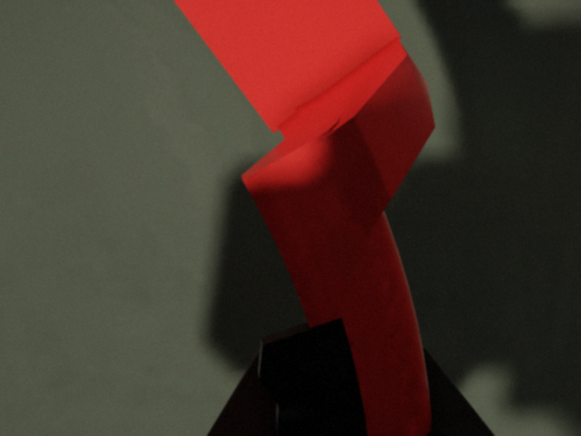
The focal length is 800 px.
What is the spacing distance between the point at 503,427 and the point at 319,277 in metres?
0.21

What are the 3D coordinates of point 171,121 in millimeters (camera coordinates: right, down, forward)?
(-38, -30, 252)

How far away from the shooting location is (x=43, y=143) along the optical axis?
24.8 cm

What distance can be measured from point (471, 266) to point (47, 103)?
147mm

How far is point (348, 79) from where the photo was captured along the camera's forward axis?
10.7 cm

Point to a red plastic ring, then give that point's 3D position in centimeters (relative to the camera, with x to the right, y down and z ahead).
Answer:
[342,80], at (0.7, -1.9, 10.9)

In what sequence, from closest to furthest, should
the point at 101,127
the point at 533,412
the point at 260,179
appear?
1. the point at 260,179
2. the point at 101,127
3. the point at 533,412

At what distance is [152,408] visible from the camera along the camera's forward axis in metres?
0.26

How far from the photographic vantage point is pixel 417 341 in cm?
9.9

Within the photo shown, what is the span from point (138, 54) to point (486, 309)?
0.14 meters

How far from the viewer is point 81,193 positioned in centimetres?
25.2

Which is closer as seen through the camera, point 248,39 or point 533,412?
point 248,39

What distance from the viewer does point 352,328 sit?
0.10 metres

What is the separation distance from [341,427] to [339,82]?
0.04 meters

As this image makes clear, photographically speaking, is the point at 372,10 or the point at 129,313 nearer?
the point at 372,10

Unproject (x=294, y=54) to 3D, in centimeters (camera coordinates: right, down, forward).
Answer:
(0.1, -2.2, 10.9)

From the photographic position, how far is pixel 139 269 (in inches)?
10.12

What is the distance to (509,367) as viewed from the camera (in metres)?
0.28
